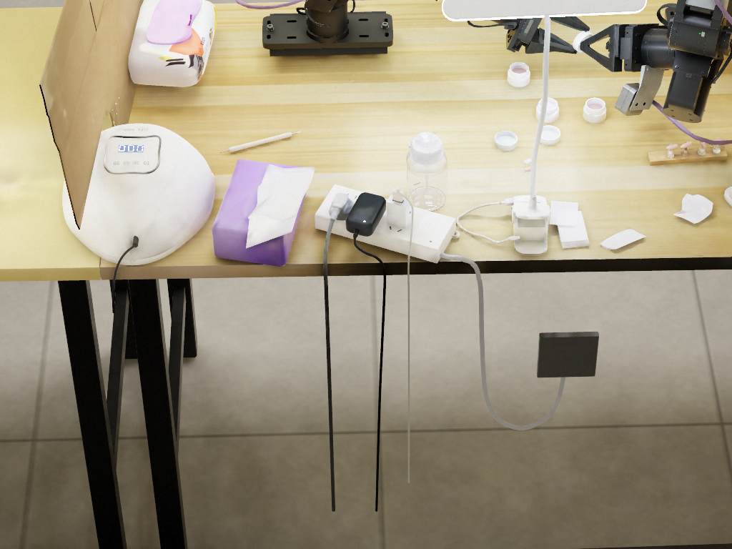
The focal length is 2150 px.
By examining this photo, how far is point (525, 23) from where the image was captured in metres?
3.121

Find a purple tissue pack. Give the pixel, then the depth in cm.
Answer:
(266, 193), 299.0 cm

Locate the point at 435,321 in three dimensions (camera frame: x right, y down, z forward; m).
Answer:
(0.128, 0.086, 3.940)

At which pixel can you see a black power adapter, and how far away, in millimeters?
(374, 211), 2971 millimeters

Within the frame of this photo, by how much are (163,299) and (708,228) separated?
50.93 inches

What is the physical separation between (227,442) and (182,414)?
106mm

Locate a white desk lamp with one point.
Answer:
(525, 222)

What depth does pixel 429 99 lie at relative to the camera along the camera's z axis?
10.608 ft

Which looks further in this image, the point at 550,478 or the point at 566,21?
the point at 550,478

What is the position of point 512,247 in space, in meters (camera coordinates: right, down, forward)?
(0.204, -0.037, 3.003)

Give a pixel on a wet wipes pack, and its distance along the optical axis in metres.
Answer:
(181,36), 3.215 metres

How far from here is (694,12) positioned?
2947mm

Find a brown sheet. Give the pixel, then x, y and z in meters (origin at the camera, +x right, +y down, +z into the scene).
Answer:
(93, 50), at (-0.380, -0.313, 2.995)

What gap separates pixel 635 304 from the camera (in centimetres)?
396.6

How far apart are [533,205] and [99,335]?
47.56 inches

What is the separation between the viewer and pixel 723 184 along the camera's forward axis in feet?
10.148

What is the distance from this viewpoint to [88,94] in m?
2.963

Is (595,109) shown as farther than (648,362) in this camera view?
No

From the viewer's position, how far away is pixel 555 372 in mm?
3133

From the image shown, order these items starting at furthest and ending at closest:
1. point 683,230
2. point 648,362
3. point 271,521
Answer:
point 648,362 > point 271,521 > point 683,230

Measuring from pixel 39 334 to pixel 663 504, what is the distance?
3.846 feet

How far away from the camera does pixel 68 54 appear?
2.863 metres
